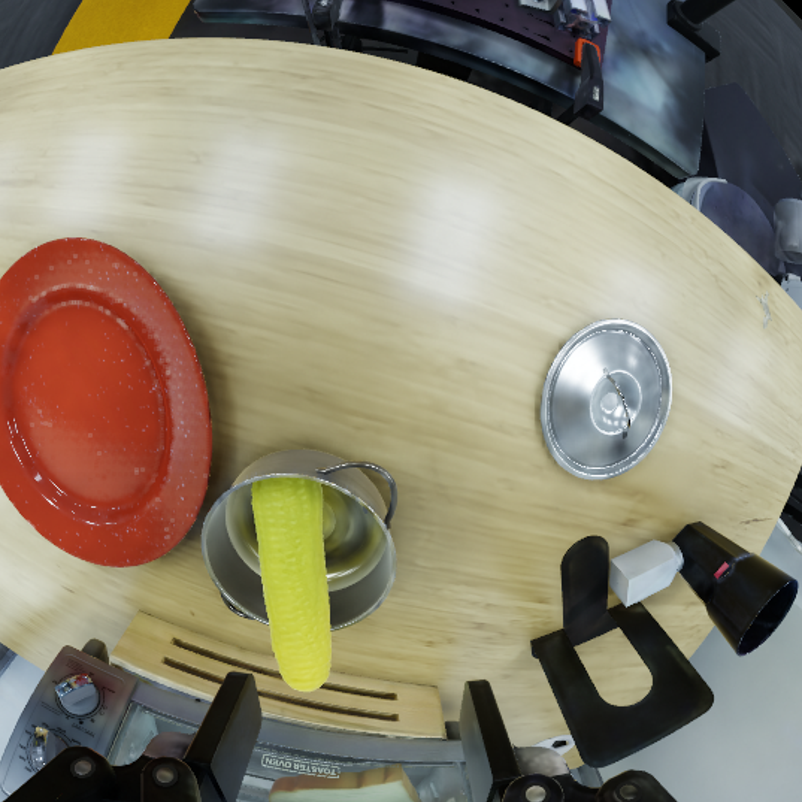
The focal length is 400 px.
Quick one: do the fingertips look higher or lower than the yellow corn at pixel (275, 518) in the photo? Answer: Lower
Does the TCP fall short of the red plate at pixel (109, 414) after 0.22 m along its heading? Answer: No
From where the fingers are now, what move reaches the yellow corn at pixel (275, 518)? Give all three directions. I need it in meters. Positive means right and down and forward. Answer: (-0.054, -0.015, 0.119)
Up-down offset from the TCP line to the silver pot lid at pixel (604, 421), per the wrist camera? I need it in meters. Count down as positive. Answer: -0.066
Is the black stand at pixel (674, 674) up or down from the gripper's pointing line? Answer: down
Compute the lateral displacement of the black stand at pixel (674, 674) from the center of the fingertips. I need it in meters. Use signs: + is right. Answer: 0.246
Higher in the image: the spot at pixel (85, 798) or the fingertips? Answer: The fingertips
